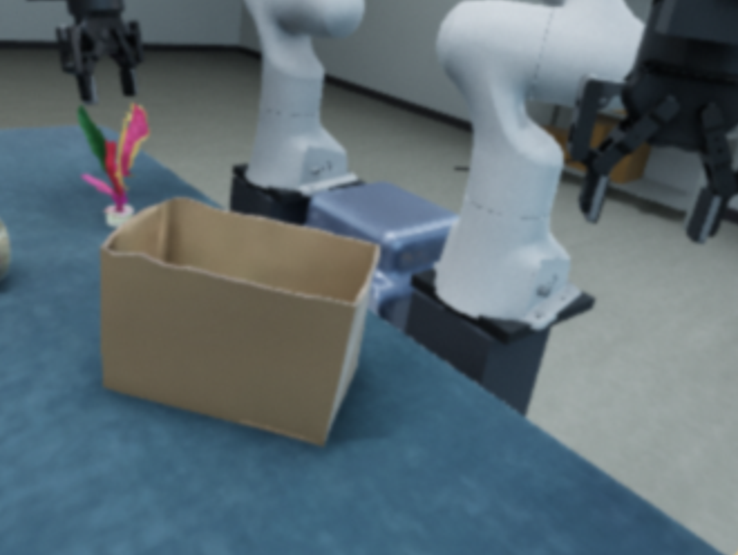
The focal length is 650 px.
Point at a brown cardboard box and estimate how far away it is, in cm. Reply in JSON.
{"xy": [191, 262], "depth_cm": 70.6}
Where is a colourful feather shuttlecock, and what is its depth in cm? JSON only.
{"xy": [135, 137], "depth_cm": 92.0}
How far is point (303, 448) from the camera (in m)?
0.59
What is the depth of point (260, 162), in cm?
119.4
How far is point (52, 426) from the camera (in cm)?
57.5
